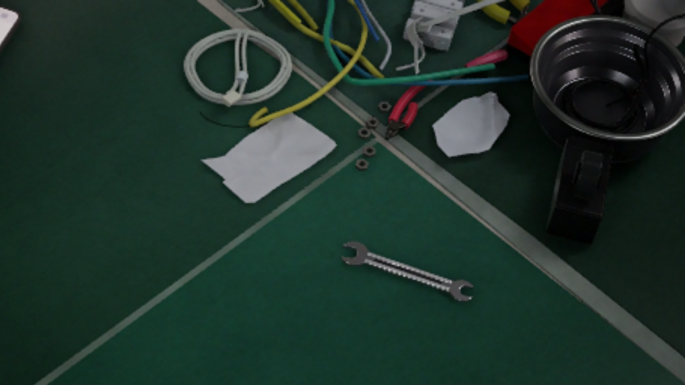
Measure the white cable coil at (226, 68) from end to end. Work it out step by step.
Physical size ≈ 11.2 cm
Endpoints: (186, 77), (290, 56)
Apparent size = √((290 - 186)² + (77 - 56)²) = 106 px
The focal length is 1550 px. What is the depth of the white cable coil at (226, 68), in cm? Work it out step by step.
Depth = focal length × physical size / apparent size = 1550 × 11.2 / 106 = 163.8 cm
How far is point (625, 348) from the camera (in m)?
1.44
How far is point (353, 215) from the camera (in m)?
1.51
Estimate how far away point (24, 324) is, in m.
1.41
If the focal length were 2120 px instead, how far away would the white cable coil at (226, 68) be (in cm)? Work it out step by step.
Depth = focal length × physical size / apparent size = 2120 × 11.2 / 106 = 224.0 cm
